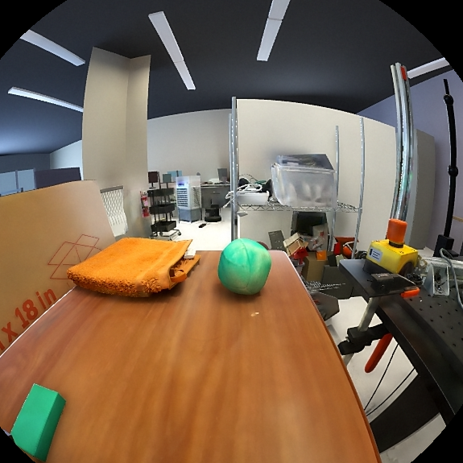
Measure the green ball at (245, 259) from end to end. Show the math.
Physical size: about 6.3 cm
Endpoints: (235, 292), (252, 240)
Apparent size = sqrt((252 - 235)^2 + (292 - 240)^2) = 55 px
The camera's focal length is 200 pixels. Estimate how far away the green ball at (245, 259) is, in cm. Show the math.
Distance from the camera = focal length * physical size / apparent size = 200 * 6.3 / 55 = 22.9 cm
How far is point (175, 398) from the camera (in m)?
0.109
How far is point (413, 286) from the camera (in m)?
0.190
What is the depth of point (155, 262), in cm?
27.8
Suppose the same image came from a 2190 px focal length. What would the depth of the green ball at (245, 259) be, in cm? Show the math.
Distance from the camera = focal length * physical size / apparent size = 2190 * 6.3 / 55 = 250.9 cm
